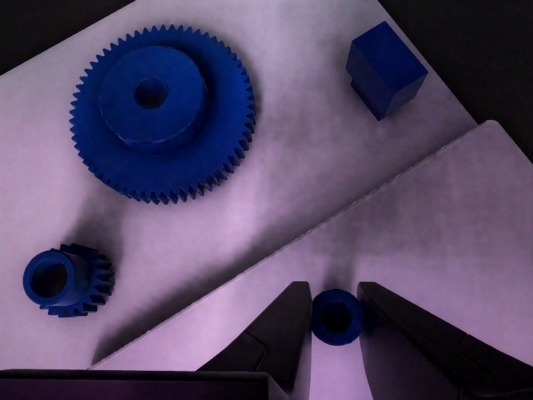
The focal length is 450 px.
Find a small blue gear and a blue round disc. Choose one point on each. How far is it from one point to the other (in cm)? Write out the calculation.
Small blue gear: at (75, 286), depth ≈ 12.6 cm
Blue round disc: at (144, 110), depth ≈ 13.6 cm
Gap across the image ≈ 5.5 cm
Depth gap = 13.6 - 12.6 = 1.0 cm
Straight-line distance = √(gap across the image² + depth gap²) = √(5.5² + 1.0²) = 5.6 cm
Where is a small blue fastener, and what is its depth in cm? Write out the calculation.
Location: (331, 317)
Edges: (337, 288), (337, 346)
Span in pixels = 346 - 288 = 58 px
Physical span ≈ 1.3 cm
Depth = focal length × physical span / span in pixels = 450 × 1.3 / 58 = 10.1 cm
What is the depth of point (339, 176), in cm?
14.9
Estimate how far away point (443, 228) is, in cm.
12.9
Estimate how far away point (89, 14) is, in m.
0.18
